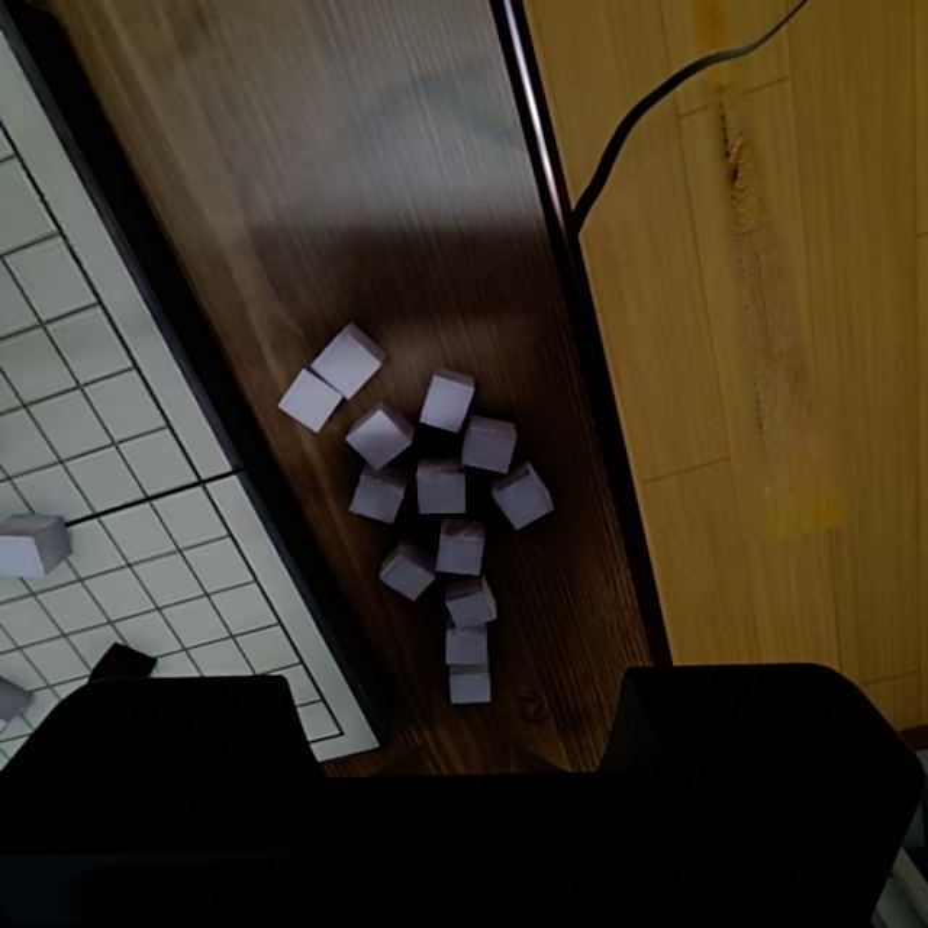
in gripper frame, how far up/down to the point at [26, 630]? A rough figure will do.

Up 0.03 metres

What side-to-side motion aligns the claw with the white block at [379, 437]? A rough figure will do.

Left 0.02 metres

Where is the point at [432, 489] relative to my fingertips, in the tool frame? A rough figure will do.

Left 0.01 metres / up 0.07 metres / forward 0.02 metres

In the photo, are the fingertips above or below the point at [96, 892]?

Above

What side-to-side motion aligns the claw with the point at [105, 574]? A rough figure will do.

Left 0.09 metres

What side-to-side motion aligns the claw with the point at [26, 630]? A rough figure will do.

Left 0.12 metres

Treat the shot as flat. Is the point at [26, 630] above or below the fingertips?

Above

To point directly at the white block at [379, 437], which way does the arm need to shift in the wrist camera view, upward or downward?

Up

